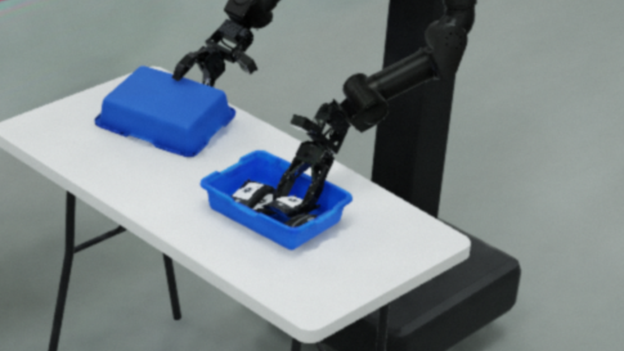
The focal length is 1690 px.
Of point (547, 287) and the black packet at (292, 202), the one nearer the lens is the black packet at (292, 202).
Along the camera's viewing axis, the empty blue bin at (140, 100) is 4.45 meters out.
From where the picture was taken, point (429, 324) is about 4.75 meters away.
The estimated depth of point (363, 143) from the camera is 6.08 meters.
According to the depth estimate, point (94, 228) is 5.48 meters from the camera.
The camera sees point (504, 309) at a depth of 5.05 meters.
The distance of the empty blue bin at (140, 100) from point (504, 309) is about 1.33 meters.
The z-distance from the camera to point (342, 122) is 4.19 meters.
